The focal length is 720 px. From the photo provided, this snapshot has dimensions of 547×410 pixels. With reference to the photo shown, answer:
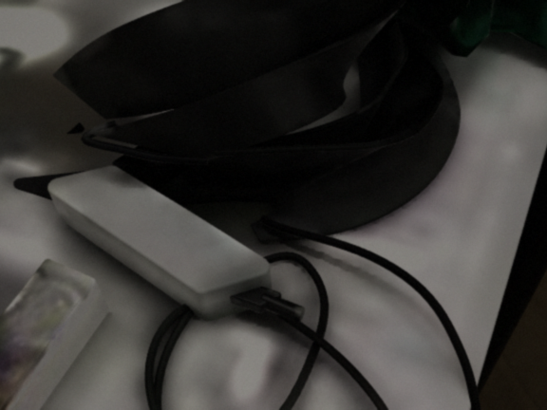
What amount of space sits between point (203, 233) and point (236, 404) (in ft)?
0.25

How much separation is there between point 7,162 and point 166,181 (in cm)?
9.9

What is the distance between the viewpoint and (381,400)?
0.30 metres

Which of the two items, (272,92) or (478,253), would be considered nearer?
(272,92)

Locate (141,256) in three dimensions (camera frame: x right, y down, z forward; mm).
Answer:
(-60, 24, 328)

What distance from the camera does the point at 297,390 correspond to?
30.3cm

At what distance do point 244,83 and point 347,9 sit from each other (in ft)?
0.19

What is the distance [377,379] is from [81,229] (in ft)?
0.53

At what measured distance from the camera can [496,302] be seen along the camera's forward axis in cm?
33.4

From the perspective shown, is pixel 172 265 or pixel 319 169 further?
pixel 319 169

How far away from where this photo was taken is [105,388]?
1.041 ft

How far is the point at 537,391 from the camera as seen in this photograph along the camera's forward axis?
1.06 metres

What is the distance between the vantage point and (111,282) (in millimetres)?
350

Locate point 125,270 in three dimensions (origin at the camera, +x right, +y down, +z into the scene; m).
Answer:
(-0.073, 0.032, 0.354)

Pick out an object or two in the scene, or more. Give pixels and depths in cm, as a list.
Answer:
- charger [199,248]: 32.6 cm

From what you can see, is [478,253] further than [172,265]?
Yes

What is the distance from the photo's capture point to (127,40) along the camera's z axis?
32.4cm

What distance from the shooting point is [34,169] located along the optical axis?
39.5 cm
